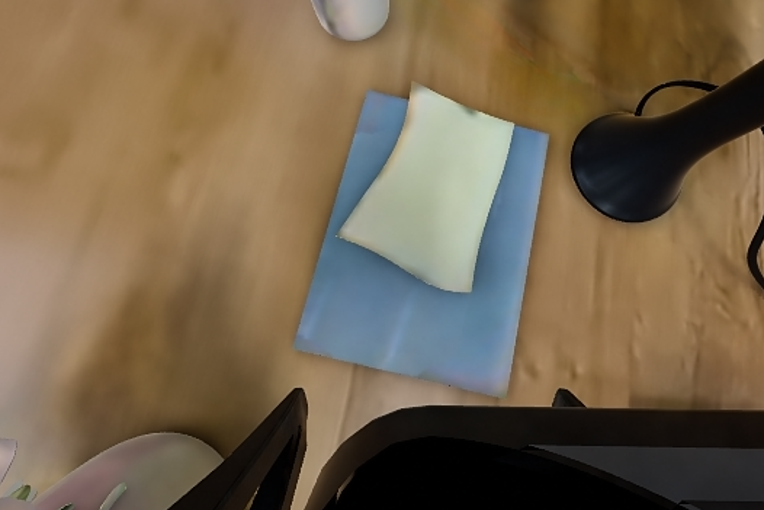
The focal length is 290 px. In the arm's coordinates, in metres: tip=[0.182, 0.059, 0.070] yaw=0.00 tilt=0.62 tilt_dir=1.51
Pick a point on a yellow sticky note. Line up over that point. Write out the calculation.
Yellow sticky note: pixel (469, 146)
Where the gripper would land: (416, 342)
Gap right in the picture: about 0.043 m
Gap up in the picture: about 0.155 m
Picture right, in the arm's axes = (cos(yaw), sin(yaw)) = (cos(0.00), sin(0.00)) = (1.000, 0.000)
Picture up, in the arm's axes = (-sin(yaw), cos(yaw)) = (0.000, 1.000)
Move = gap right * picture right + gap up * picture up = 0.043 * (1.000, 0.000) + 0.155 * (0.000, 1.000) = (0.043, 0.155) m
Goal = tip + move = (0.182, 0.059) + (0.043, 0.155) = (0.225, 0.214) m
Length of the move = sqrt(0.043^2 + 0.155^2) = 0.161 m
Already lined up (within 0.02 m)? 0.161 >= 0.02, so no
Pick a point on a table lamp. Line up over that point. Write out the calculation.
Table lamp: pixel (609, 164)
Where the gripper would land: (416, 342)
Gap right in the picture: about 0.155 m
Gap up in the picture: about 0.139 m
Picture right, in the arm's axes = (cos(yaw), sin(yaw)) = (cos(0.00), sin(0.00)) = (1.000, 0.000)
Picture up, in the arm's axes = (-sin(yaw), cos(yaw)) = (0.000, 1.000)
Move = gap right * picture right + gap up * picture up = 0.155 * (1.000, 0.000) + 0.139 * (0.000, 1.000) = (0.155, 0.139) m
Goal = tip + move = (0.182, 0.059) + (0.155, 0.139) = (0.337, 0.198) m
Length of the move = sqrt(0.155^2 + 0.139^2) = 0.208 m
Already lined up (within 0.02 m)? 0.208 >= 0.02, so no
